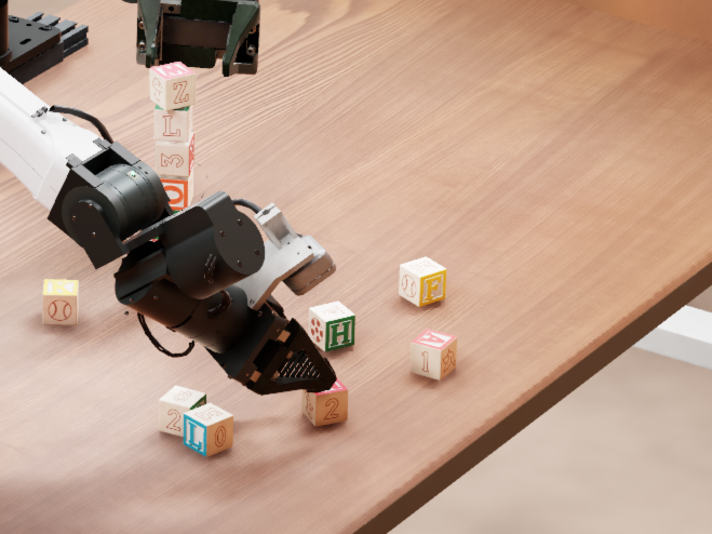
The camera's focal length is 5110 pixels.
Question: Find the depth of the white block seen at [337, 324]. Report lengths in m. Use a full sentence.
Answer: From the lens, the white block seen at [337, 324] is about 4.42 metres away.

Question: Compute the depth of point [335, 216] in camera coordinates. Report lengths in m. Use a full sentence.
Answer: Point [335, 216] lies at roughly 4.67 metres from the camera.

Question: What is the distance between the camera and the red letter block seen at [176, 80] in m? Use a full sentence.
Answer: From the lens, the red letter block seen at [176, 80] is about 4.40 metres away.

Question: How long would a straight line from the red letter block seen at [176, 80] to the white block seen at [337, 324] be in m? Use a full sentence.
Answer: The vector from the red letter block seen at [176, 80] to the white block seen at [337, 324] has a length of 0.25 metres.

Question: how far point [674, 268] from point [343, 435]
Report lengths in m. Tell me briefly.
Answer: Straight-line distance, point [674, 268] to point [343, 435]: 0.44 metres.

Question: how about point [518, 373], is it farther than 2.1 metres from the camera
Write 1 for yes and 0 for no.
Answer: 1

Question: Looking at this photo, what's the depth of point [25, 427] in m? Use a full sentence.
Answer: Relative to the camera, point [25, 427] sits at a depth of 4.29 metres.

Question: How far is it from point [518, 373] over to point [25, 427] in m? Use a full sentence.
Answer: Point [518, 373] and point [25, 427] sit about 0.43 metres from each other.

